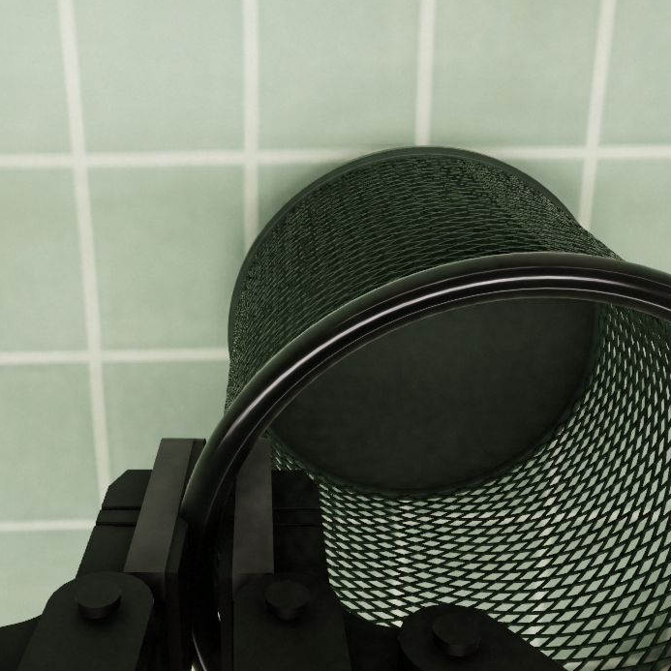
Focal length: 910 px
Which sits closer to the camera, the black mesh cup at <459, 301> or the spot at pixel <156, 25>, in this frame? Format: JSON
Answer: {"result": "black mesh cup at <459, 301>"}
Which sits closer to the camera, the spot at pixel <596, 107> or the spot at pixel <515, 209>, in this frame? Format: JSON
Answer: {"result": "spot at pixel <515, 209>"}
If you measured straight from the spot at pixel <156, 25> to the black mesh cup at <459, 301> with a ruler, what would you get in inches? A rough figure will do. Format: JSON
Answer: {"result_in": 5}
What's the distance to the spot at pixel <445, 313> from the camera position in inches? A rough figure will do. Format: JSON
Answer: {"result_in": 8}
In three-dimensional space, how far apart are the spot at pixel <114, 462> and the spot at pixel <615, 236> in inches? A rough figure will do. Format: JSON
Answer: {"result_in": 5}
Is the spot at pixel <615, 236> less than 20 inches away from where the picture was taken? Format: JSON
Answer: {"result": true}
Tell me how far into the scene the spot at pixel <114, 462> sits, measured from the camera. Report lengths in inches. A rough figure will do. Format: JSON
Answer: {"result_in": 9}
Estimate the camera's range to the spot at pixel <136, 168>. Report lengths in inches. A rough figure will do. Format: JSON
Answer: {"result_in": 8}
